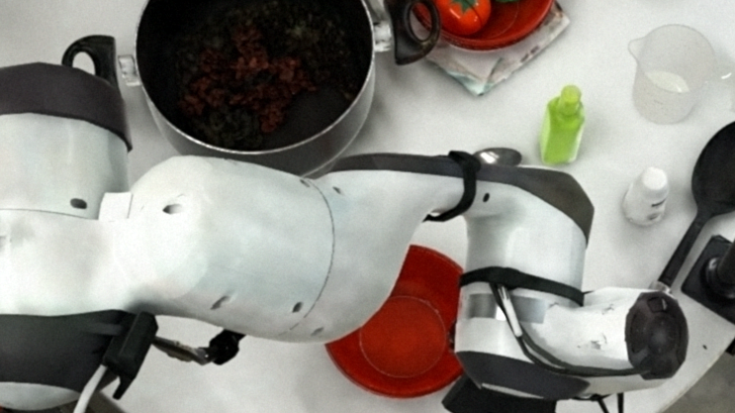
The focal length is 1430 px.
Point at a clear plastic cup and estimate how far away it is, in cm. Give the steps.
Pixel: (672, 61)
Edge pixels: (682, 24), (691, 108)
Span in pixels = √((691 − 682)² + (108 − 24)²) = 84 px
Real span ≈ 9.0 cm
Distance from the camera = focal length × real span / span in pixels = 1430 × 9.0 / 84 = 153.2 cm
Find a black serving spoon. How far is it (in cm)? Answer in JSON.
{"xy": [728, 185], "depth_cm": 154.1}
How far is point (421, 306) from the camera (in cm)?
147.7
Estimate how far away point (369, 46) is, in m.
1.51
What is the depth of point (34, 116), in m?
0.86
